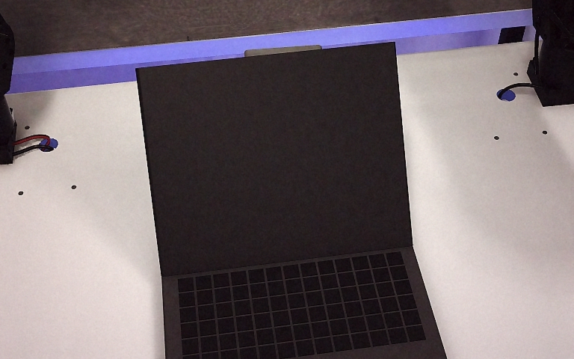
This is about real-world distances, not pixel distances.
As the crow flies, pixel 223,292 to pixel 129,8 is 43.1 centimetres.
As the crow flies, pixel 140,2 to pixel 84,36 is 8.3 centimetres.
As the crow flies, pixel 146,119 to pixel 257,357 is 21.5 centimetres.
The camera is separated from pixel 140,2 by 98.8 centimetres.
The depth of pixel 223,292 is 69.6 centimetres.
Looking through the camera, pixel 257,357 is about 65.6 centimetres away.
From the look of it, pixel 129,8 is 98.1 centimetres from the camera.
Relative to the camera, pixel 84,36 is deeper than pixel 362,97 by 24.1 centimetres.
